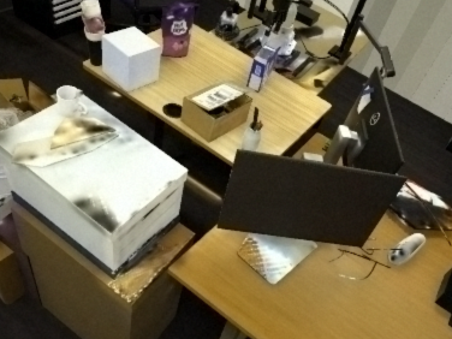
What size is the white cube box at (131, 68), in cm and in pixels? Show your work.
Real size ≈ 25.4 cm
Endpoints: (131, 27), (131, 91)
Size in the image = 91 - 27 = 64 px
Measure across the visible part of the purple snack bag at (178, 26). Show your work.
Real size ≈ 23.3 cm
Endpoints: (175, 57), (181, 2)
Size in the image = √((181 - 175)² + (57 - 2)²) = 55 px
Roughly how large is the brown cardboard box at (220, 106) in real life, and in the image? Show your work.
Real size ≈ 30.2 cm
Endpoints: (186, 125), (253, 89)
Size in the image = √((253 - 186)² + (125 - 89)²) = 76 px
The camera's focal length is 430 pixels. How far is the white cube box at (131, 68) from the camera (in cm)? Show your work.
Distance = focal length · real size / size in the image = 430 · 25.4 / 64 = 170.7 cm
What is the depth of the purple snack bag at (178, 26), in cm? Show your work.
Distance = focal length · real size / size in the image = 430 · 23.3 / 55 = 182.2 cm
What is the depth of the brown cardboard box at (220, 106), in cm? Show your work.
Distance = focal length · real size / size in the image = 430 · 30.2 / 76 = 170.9 cm
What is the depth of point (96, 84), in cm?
308.9
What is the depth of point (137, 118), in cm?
296.1
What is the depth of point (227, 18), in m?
2.279
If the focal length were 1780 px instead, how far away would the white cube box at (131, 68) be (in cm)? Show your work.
Distance = focal length · real size / size in the image = 1780 · 25.4 / 64 = 706.4 cm
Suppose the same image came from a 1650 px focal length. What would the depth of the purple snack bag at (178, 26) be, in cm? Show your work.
Distance = focal length · real size / size in the image = 1650 · 23.3 / 55 = 699.0 cm
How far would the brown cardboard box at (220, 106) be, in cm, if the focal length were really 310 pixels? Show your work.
Distance = focal length · real size / size in the image = 310 · 30.2 / 76 = 123.2 cm
